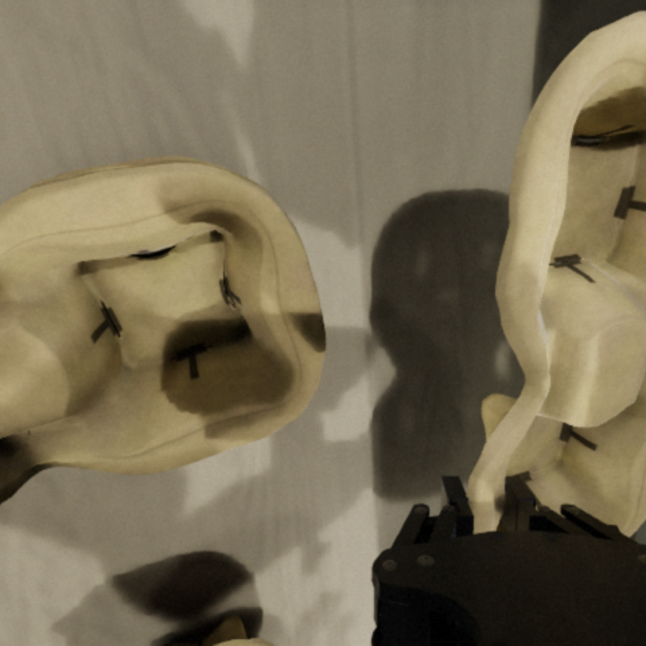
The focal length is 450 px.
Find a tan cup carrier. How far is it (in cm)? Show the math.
Pixel: (31, 299)
Opposite edges: (59, 181), (157, 473)
Apparent size = sqrt((157 - 59)^2 + (473 - 181)^2) = 308 px
True size: about 10.6 cm
Distance = focal length * true size / apparent size = 450 * 10.6 / 308 = 15.5 cm
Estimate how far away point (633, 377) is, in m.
0.171
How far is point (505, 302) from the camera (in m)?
0.134
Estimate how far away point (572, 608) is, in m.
0.102
